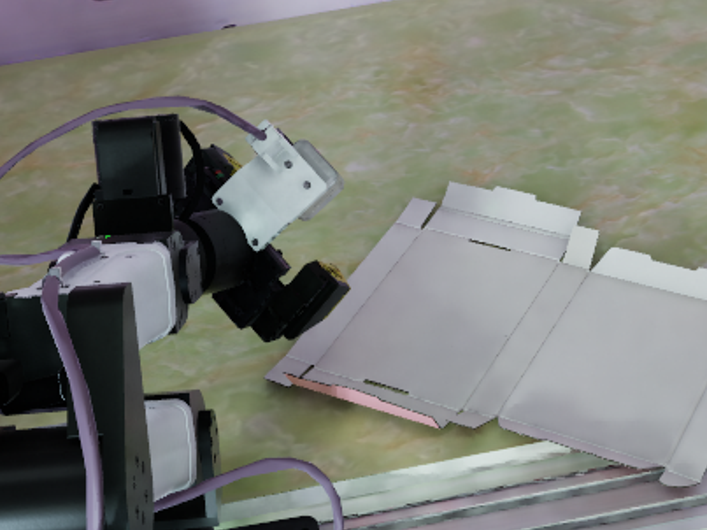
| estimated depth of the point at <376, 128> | 1.44 m |
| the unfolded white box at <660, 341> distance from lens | 1.15 m |
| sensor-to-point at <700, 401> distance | 1.10 m |
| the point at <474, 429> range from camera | 1.07 m |
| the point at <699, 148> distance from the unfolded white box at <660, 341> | 0.28 m |
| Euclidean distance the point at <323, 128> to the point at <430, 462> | 0.47 m |
